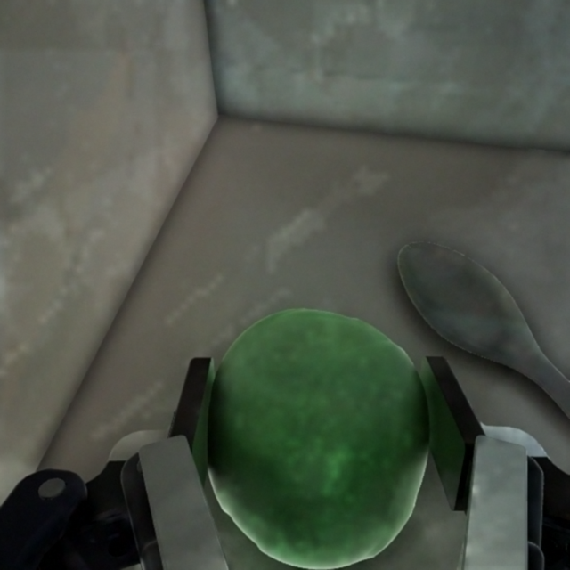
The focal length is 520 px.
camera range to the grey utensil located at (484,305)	20.8 centimetres
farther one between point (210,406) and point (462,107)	point (462,107)
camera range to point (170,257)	23.1 centimetres
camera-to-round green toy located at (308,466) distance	12.0 centimetres
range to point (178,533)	8.5 centimetres
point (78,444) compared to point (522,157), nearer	point (78,444)
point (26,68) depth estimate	13.7 centimetres
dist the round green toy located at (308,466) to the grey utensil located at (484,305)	12.1 centimetres
